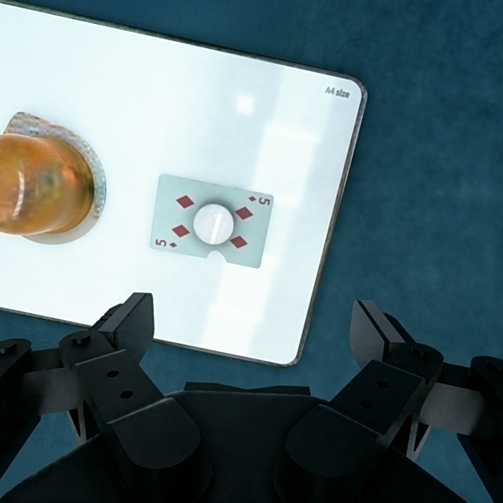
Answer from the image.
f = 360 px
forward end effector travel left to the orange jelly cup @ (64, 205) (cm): 9
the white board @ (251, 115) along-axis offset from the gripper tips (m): 0.12
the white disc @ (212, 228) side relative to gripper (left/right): left
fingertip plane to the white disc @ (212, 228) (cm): 10
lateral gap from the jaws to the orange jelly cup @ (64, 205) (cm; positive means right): -13
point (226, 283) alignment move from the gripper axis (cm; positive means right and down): [-2, 3]
